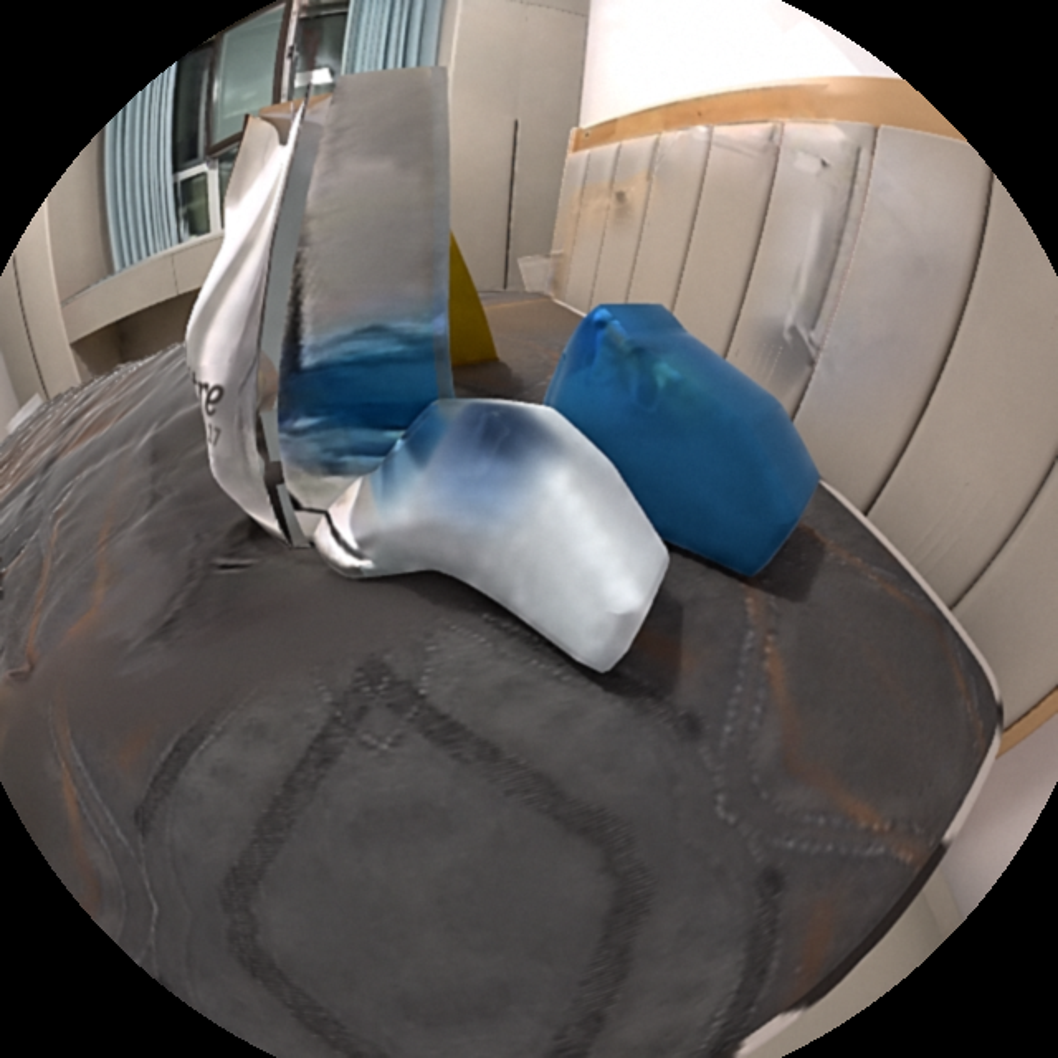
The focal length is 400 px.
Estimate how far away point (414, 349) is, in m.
0.207
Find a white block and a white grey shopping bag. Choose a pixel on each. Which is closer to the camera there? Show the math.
White block: pixel (524, 475), depth ≈ 19.5 cm
White grey shopping bag: pixel (308, 243), depth ≈ 15.3 cm
Depths: 15.3 < 19.5
Closer: white grey shopping bag
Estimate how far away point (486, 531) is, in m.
0.210
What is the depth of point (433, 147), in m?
0.132
